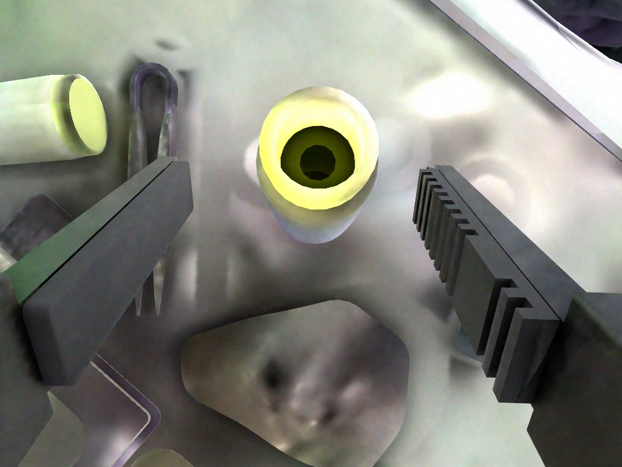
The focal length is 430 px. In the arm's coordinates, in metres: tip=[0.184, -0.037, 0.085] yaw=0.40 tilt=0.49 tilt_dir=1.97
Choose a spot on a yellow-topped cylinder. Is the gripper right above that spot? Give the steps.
Yellow-topped cylinder: pixel (293, 141)
Where the gripper would land: (305, 196)
Offset right in the picture ≈ -0.004 m
Offset up in the picture ≈ 0.014 m
Picture right, in the arm's axes = (cos(yaw), sin(yaw)) = (cos(0.40), sin(0.40)) = (0.921, 0.389)
Picture up, in the arm's axes = (-sin(yaw), cos(yaw)) = (-0.389, 0.921)
Move = offset right × picture right + offset up × picture up = -0.004 × (0.921, 0.389) + 0.014 × (-0.389, 0.921) = (-0.009, 0.011) m
New position = tip + move = (0.184, -0.037) + (-0.009, 0.011) = (0.175, -0.026) m
Distance to move = √((-0.009)² + 0.011²) = 0.014 m
Lined up (within 0.02 m)? 0.014 < 0.02, so yes
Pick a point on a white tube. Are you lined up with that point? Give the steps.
White tube: pixel (66, 112)
Where the gripper would land: (305, 196)
Offset right in the picture ≈ -0.097 m
Offset up in the picture ≈ 0.038 m
Picture right, in the arm's axes = (cos(yaw), sin(yaw)) = (cos(0.40), sin(0.40)) = (0.921, 0.389)
Picture up, in the arm's axes = (-sin(yaw), cos(yaw)) = (-0.389, 0.921)
Move = offset right × picture right + offset up × picture up = -0.097 × (0.921, 0.389) + 0.038 × (-0.389, 0.921) = (-0.104, -0.003) m
New position = tip + move = (0.184, -0.037) + (-0.104, -0.003) = (0.080, -0.040) m
Distance to move = √((-0.104)² + (-0.003)²) = 0.104 m
Lined up (within 0.02 m)? 0.104 ≥ 0.02, so no
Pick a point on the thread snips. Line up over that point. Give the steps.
Thread snips: pixel (166, 149)
Where the gripper would land: (305, 196)
Offset right in the picture ≈ -0.066 m
Offset up in the picture ≈ 0.030 m
Picture right, in the arm's axes = (cos(yaw), sin(yaw)) = (cos(0.40), sin(0.40)) = (0.921, 0.389)
Picture up, in the arm's axes = (-sin(yaw), cos(yaw)) = (-0.389, 0.921)
Move = offset right × picture right + offset up × picture up = -0.066 × (0.921, 0.389) + 0.030 × (-0.389, 0.921) = (-0.072, 0.002) m
New position = tip + move = (0.184, -0.037) + (-0.072, 0.002) = (0.112, -0.035) m
Distance to move = √((-0.072)² + 0.002²) = 0.072 m
Lined up before moving (within 0.02 m)? 0.072 ≥ 0.02, so no
